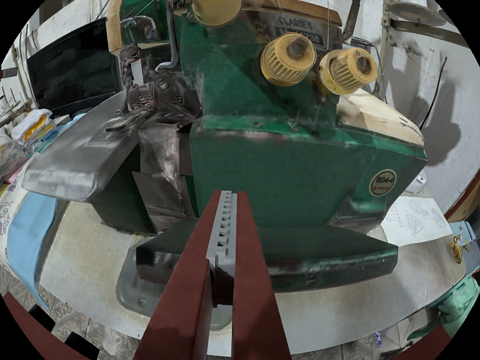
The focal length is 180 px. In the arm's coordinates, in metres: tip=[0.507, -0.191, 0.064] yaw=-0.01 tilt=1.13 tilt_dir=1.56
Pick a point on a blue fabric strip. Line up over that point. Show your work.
Blue fabric strip: pixel (40, 215)
Going straight down, the gripper lands at: (229, 237)
Error right in the picture ≈ -0.266 m
Error up in the picture ≈ 0.015 m
Picture right, in the arm's axes = (cos(yaw), sin(yaw)) = (cos(-0.01), sin(-0.01)) = (1.000, -0.010)
Picture up, in the arm's axes = (-sin(yaw), cos(yaw)) = (0.010, 1.000)
Move = error right × picture right + error up × picture up = -0.266 × (1.000, -0.010) + 0.015 × (0.010, 1.000) = (-0.266, 0.018) m
New position = tip + move = (0.507, -0.191) + (-0.266, 0.018) = (0.241, -0.173) m
Length of the move = √((-0.266)² + 0.018²) = 0.267 m
Lined up before the move (within 0.02 m)? 0.267 ≥ 0.02, so no
